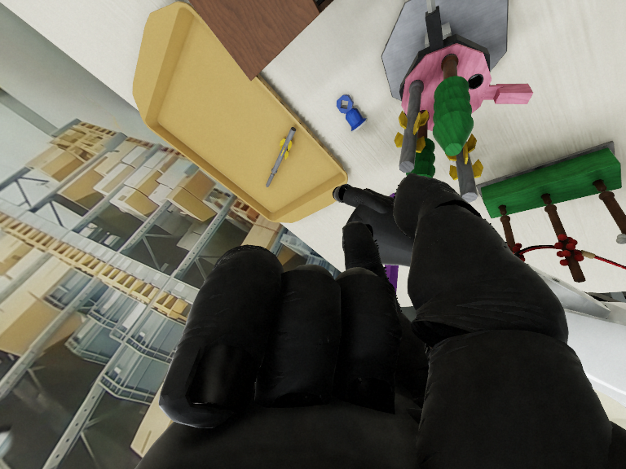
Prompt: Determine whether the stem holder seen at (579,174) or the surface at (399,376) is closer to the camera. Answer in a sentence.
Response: The surface at (399,376) is closer to the camera.

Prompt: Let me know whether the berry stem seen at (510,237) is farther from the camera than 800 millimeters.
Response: no

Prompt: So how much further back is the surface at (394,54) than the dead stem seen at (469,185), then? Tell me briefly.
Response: 139 millimeters more distance.

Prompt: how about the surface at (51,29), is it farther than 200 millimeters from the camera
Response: yes

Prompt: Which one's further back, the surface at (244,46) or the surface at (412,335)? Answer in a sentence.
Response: The surface at (244,46) is deeper.

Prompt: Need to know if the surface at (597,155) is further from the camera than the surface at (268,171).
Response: no

